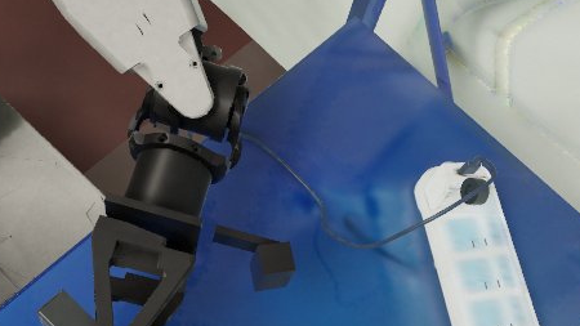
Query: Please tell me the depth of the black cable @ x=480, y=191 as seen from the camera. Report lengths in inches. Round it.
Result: 25 in
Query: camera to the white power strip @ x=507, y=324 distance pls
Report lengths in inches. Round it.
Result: 27 in
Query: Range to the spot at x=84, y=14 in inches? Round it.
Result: 22 in
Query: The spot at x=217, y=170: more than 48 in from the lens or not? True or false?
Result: False
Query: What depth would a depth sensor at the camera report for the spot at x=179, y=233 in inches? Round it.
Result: 21 in
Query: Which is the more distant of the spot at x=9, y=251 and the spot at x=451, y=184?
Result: The spot at x=9, y=251
